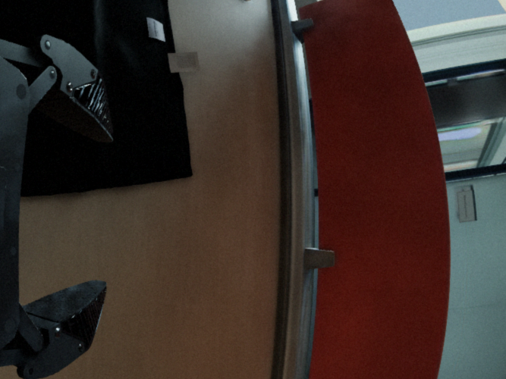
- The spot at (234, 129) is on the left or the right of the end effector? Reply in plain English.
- Relative to the end effector, the spot at (234, 129) falls on the right.
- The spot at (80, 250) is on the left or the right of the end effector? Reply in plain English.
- Relative to the end effector, the spot at (80, 250) falls on the left.
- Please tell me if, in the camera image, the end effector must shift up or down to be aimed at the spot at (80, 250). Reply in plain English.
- To line up on the spot at (80, 250), the camera view shows the gripper should go down.
